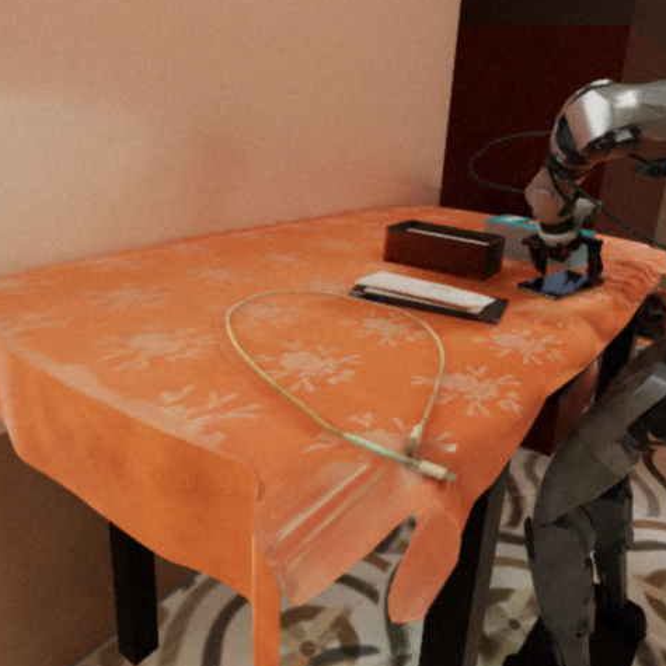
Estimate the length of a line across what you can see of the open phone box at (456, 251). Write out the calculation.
True span: about 20.0 cm
Edge pixels: (384, 239), (501, 260)
Span in pixels = sqrt((501 - 384)^2 + (260 - 239)^2) = 119 px
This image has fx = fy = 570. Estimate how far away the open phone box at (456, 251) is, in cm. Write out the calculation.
Depth = focal length * true span / span in pixels = 570 * 20.0 / 119 = 95.8 cm
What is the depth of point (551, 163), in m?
0.672
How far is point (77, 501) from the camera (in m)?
0.972
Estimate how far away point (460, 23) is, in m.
1.672
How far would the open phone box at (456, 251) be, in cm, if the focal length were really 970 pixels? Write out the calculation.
Depth = focal length * true span / span in pixels = 970 * 20.0 / 119 = 163.0 cm
